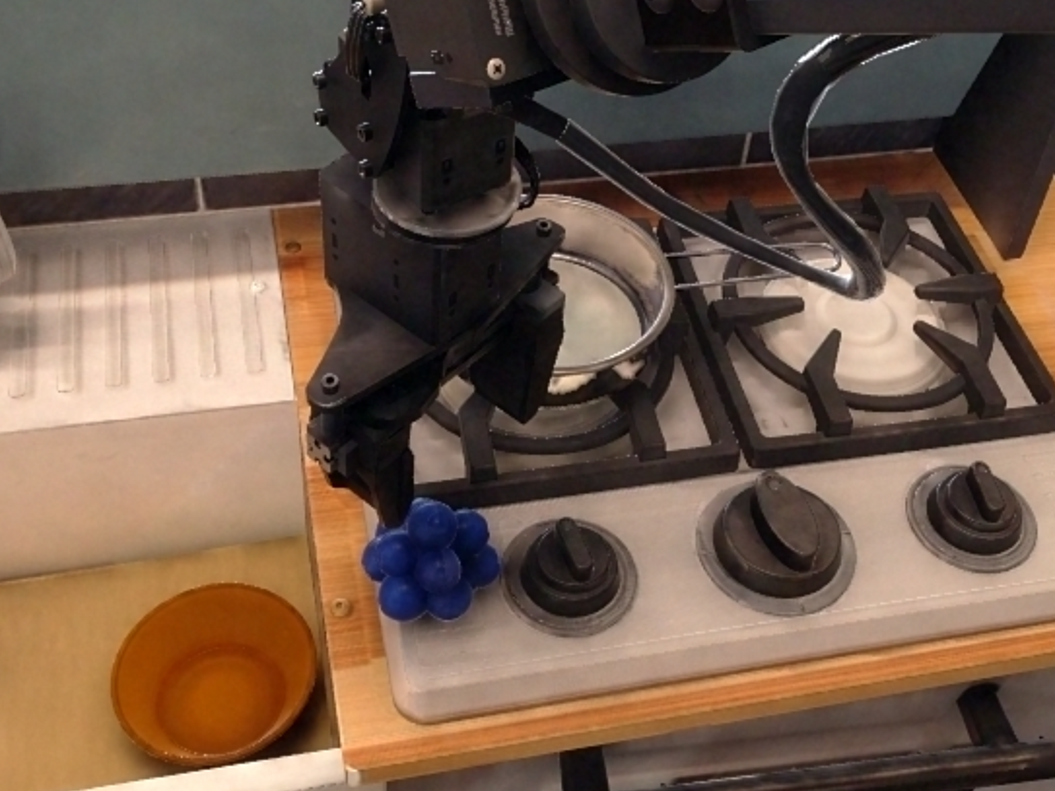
**Question:** To grasp the orange bowl, what opening width is needed?
A. 153mm B. 41mm C. 80mm
**Answer:** C. 80mm

**Question:** When you look at this photo, can you tell me which of the two, the stove knob at column 770, row 533 or the orange bowl, is positioned farther away from the camera that took it?
A. the stove knob B. the orange bowl
**Answer:** B. the orange bowl

**Question:** I'd like to know the width of the stove knob at column 770, row 533.
A. 93mm B. 46mm C. 189mm D. 382mm
**Answer:** B. 46mm

**Question:** what is distance between the stove knob at column 770, row 533 and the orange bowl at column 183, row 659
A. 1891mm B. 965mm C. 492mm D. 251mm
**Answer:** D. 251mm

